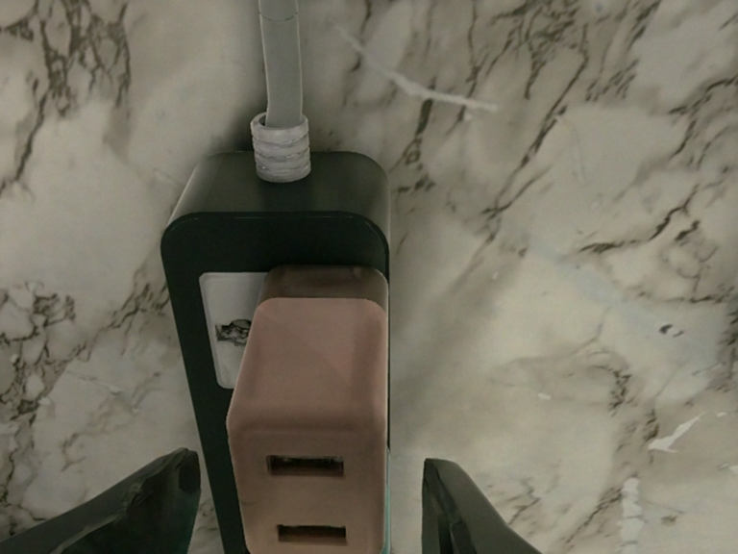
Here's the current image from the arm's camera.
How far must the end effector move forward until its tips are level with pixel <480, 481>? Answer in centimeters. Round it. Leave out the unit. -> 5
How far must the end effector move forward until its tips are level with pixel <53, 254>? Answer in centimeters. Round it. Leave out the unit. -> 6
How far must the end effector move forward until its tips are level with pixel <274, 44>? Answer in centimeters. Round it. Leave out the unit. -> 5
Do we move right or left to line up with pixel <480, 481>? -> right
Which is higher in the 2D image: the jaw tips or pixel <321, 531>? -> The jaw tips.
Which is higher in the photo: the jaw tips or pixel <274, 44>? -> Pixel <274, 44>.
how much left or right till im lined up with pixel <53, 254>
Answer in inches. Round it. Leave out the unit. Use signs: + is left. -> 3
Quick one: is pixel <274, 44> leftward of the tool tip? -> Yes.
